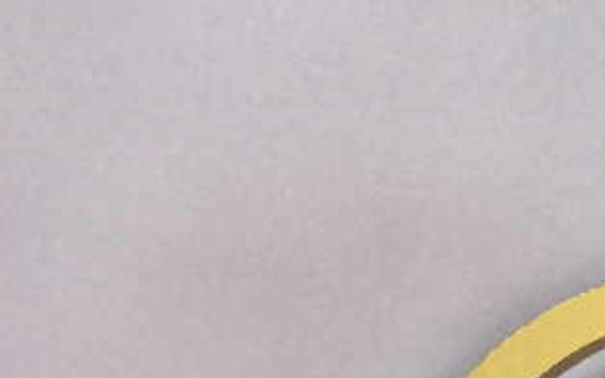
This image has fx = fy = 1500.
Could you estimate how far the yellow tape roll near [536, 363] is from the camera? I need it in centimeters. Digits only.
20.4

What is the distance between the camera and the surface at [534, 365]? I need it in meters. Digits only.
0.204

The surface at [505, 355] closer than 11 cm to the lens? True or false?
False

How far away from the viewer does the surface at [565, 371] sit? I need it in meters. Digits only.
0.204

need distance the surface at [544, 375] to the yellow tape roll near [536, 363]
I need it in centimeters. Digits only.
0.2

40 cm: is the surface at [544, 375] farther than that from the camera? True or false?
False

